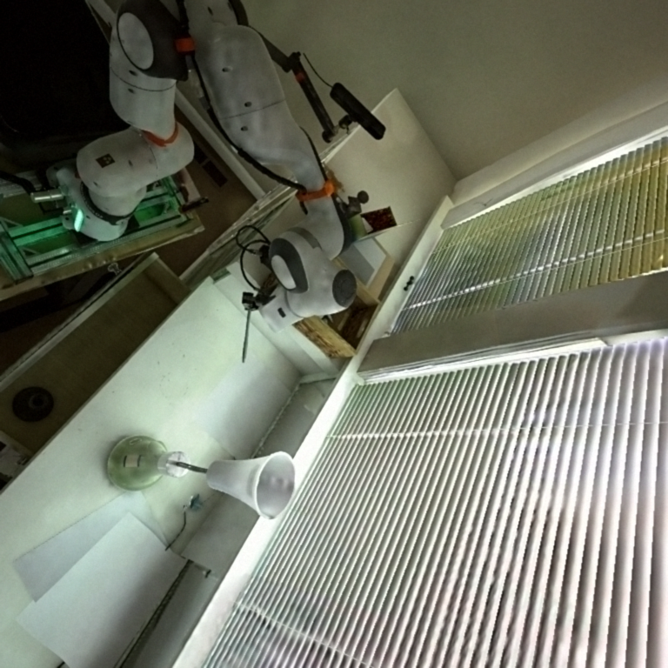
Work out how far the brown rectangular box seen at (384, 273) is from the spot at (90, 403).
Answer:
approximately 92 cm
Measure the straight-line distance from the spot at (208, 389) to the spot at (86, 114).
Answer:
approximately 75 cm
Is the brown rectangular box seen at (384, 273) more in the foreground than the spot at (25, 297)?
Answer:
yes
Compute the depth of the spot at (16, 446) in camera coordinates.
Answer:
approximately 109 cm
